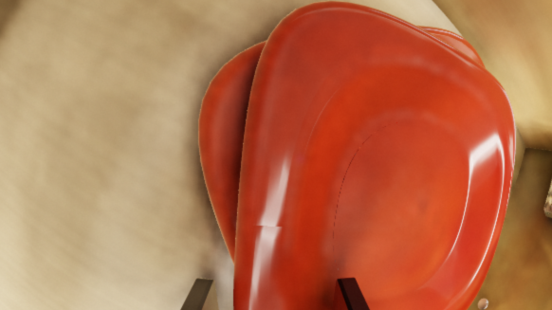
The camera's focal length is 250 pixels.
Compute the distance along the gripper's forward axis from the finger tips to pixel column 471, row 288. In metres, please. It's 0.011 m.
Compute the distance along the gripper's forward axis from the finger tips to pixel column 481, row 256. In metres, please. It's 0.014 m.
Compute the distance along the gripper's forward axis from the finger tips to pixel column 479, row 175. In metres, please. It's 0.022 m.
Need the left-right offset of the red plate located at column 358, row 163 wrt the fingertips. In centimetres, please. 3.1 cm to the right, more or less.
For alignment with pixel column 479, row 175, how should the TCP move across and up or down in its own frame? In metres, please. Shift 0.108 m to the right and 0.045 m up.
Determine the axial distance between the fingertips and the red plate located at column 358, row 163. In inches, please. 0.3 in forward.
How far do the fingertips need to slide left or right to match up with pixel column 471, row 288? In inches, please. From here, 4.4 in to the right.
